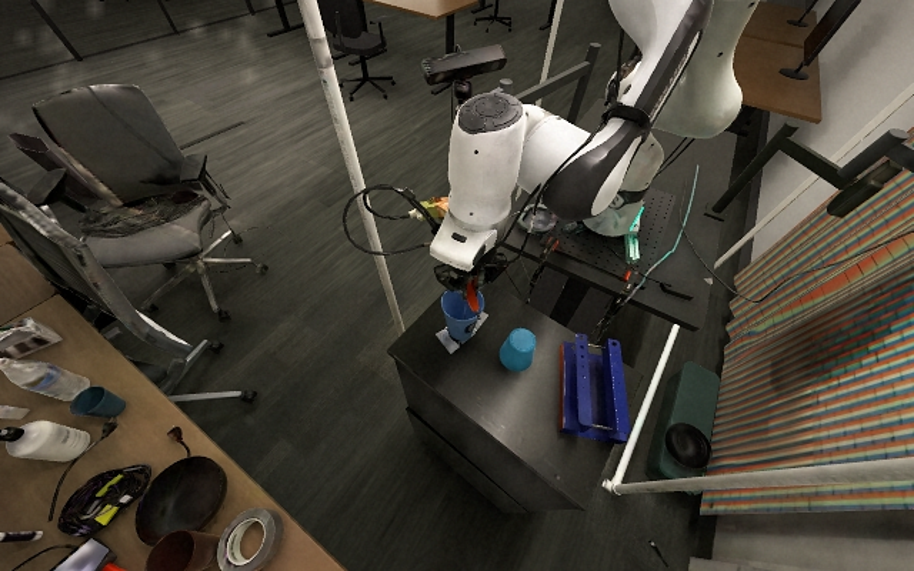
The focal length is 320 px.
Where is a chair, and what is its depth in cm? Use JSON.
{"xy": [39, 249], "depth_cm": 97.8}
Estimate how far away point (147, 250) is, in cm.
152.7
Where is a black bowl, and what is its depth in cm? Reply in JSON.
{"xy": [186, 494], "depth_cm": 76.1}
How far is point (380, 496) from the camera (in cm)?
137.7
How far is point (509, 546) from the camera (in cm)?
129.3
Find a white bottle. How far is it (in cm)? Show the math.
Position in the image: (34, 446)
Edges: (44, 421), (44, 459)
Size in pixels = 459 - 421 = 38 px
Actual size ~ 8.9 cm
Depth = focal length * actual size / size in pixels = 320 * 8.9 / 38 = 74.9 cm
